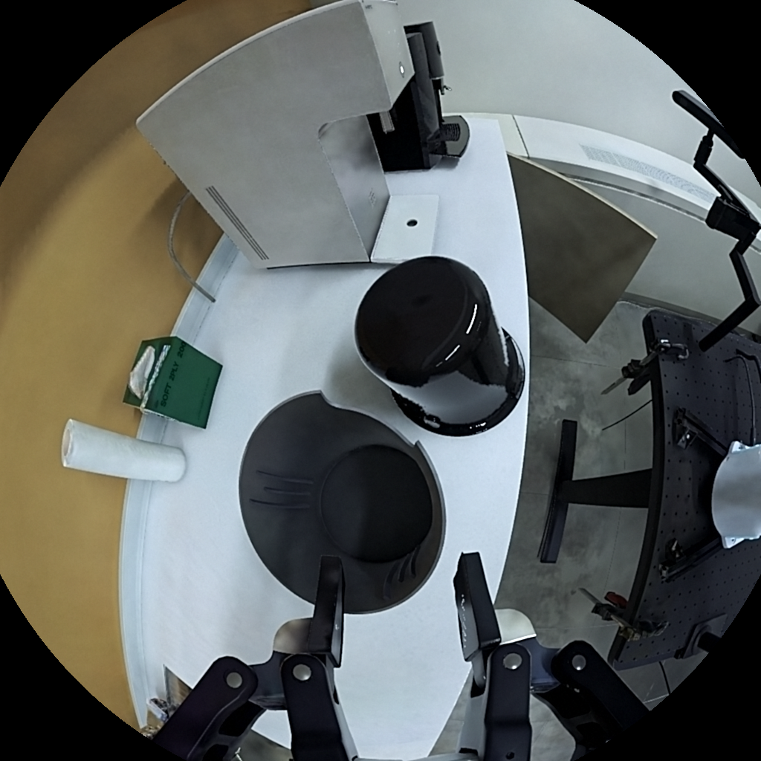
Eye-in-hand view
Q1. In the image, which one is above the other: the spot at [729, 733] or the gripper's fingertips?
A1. The gripper's fingertips

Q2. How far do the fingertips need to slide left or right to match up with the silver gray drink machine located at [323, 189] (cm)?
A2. Left: 7.9 centimeters

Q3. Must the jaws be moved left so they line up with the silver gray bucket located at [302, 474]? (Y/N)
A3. Y

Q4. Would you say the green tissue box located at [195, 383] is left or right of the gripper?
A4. Left

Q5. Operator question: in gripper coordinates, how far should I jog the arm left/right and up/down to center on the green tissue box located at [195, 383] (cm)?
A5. Left: 30.0 centimeters / down: 6.0 centimeters

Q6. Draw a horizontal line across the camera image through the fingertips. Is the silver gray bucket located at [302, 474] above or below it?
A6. Above

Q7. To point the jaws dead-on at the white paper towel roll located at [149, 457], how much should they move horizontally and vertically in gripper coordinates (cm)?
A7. Left: 35.6 centimeters / down: 13.8 centimeters

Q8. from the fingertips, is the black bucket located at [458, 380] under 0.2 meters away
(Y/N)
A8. Y

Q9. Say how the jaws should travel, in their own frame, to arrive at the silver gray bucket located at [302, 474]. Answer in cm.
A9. Left: 9.1 centimeters / down: 10.7 centimeters / forward: 17.2 centimeters

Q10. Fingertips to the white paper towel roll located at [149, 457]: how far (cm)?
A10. 43.3 centimeters

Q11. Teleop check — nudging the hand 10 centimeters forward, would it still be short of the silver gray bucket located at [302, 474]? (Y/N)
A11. Y

